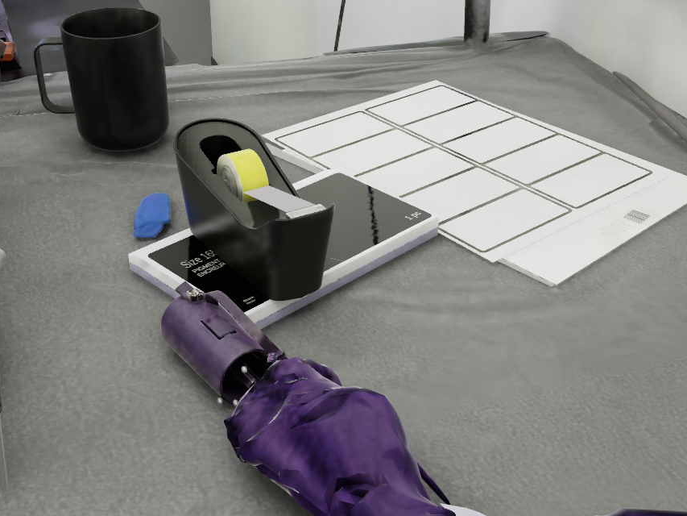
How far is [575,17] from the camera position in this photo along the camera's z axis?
3.552 ft

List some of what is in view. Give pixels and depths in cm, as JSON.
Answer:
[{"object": "purple umbrella", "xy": [337, 450], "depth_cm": 46.3}, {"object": "black mug", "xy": [117, 69], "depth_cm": 80.8}, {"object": "black tape dispenser", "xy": [239, 230], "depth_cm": 63.2}]

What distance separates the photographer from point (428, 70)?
3.396ft

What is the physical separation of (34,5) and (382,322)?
776 millimetres

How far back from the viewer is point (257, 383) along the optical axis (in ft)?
1.726

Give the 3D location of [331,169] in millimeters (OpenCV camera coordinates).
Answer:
(-10, -71, 797)

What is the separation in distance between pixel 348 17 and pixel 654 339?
1.236 m

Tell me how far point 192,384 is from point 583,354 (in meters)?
0.241

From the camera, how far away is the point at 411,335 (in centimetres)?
63.1

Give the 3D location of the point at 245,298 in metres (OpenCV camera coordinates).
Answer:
(-0.063, 0.026, 0.634)

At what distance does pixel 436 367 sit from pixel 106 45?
0.392 m

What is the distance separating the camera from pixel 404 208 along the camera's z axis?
2.426 feet

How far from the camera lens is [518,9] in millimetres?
1195

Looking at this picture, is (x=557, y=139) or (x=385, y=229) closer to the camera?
(x=385, y=229)

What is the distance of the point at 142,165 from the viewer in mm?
827

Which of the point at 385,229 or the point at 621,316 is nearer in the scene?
the point at 621,316

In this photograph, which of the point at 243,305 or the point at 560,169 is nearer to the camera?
the point at 243,305

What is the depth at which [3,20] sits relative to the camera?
3.639ft
